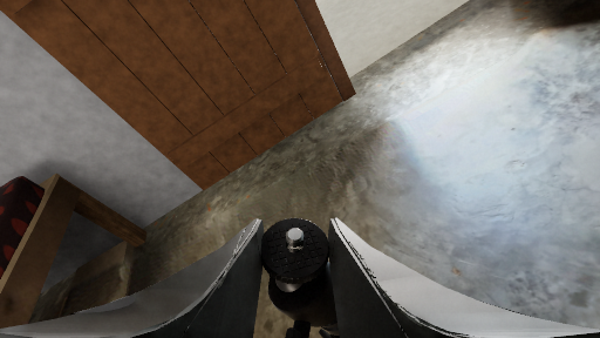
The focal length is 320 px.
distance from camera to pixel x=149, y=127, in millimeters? 1228 mm
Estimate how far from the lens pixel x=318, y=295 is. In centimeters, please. 12.4 cm
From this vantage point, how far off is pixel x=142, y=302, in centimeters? 5.2 cm
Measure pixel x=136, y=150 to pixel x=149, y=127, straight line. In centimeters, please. 15.0 cm
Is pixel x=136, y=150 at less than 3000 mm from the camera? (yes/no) yes
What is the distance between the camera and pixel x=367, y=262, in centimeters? 7.3 cm
